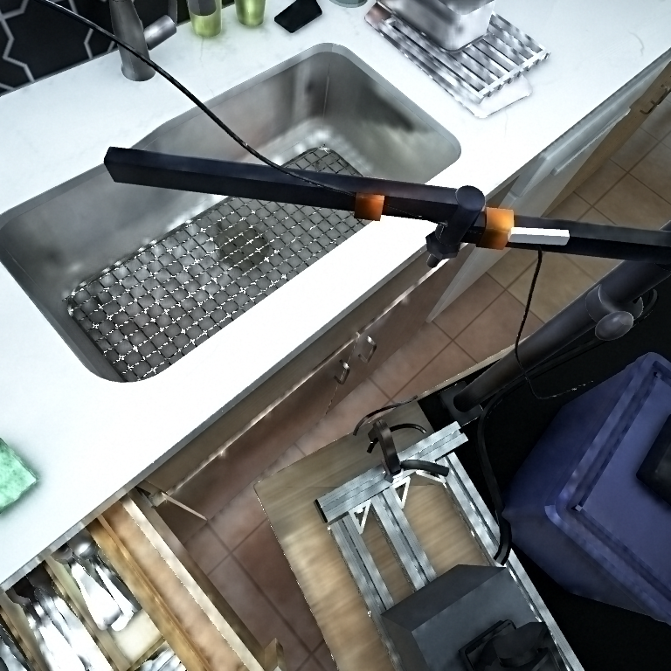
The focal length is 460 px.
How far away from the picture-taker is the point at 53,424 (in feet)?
1.84

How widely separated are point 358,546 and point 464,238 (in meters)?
0.52

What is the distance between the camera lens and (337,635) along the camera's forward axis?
69.1 cm

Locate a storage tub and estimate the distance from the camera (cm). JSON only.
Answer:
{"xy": [588, 453], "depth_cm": 59.3}

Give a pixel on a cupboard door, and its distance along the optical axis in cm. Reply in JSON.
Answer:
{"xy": [287, 419], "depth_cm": 105.3}

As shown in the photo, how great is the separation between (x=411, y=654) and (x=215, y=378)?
421 mm

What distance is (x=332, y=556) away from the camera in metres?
0.73

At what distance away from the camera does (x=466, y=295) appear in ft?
6.01

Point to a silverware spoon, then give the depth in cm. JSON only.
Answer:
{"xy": [106, 605], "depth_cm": 63.5}

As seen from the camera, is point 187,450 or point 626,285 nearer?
point 626,285

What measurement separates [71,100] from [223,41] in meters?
0.31

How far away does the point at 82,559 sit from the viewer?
2.223 feet

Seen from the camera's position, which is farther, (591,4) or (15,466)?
(591,4)

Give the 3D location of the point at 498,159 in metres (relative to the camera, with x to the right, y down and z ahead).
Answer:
(0.302, -0.327, 0.861)

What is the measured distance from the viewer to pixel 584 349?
0.91 m

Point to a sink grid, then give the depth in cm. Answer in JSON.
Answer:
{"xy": [117, 370], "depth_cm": 80.0}

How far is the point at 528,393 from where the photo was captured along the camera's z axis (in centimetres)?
87.8

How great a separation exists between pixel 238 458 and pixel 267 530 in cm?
52.8

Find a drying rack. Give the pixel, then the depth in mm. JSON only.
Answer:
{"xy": [517, 70], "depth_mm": 954}

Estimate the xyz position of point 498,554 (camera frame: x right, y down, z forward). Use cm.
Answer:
(23.9, 32.2, 68.2)

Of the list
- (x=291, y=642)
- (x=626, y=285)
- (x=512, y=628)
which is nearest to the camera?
(x=626, y=285)

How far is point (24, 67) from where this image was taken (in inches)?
29.99
